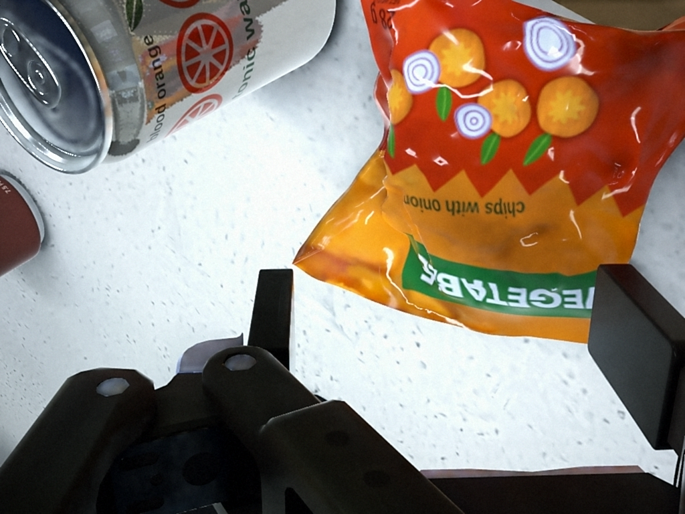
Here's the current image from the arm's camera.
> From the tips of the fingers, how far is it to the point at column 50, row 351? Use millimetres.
About 437 mm.
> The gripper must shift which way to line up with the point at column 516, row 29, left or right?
Right.
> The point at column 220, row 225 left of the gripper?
Yes.
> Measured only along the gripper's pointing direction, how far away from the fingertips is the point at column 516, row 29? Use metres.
About 0.038 m.
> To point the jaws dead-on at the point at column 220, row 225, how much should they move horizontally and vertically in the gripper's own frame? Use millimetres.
Left 69 mm, then down 50 mm.
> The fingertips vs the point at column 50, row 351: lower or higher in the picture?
Higher.
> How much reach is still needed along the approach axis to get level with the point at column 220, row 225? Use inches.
About 7.4 in.
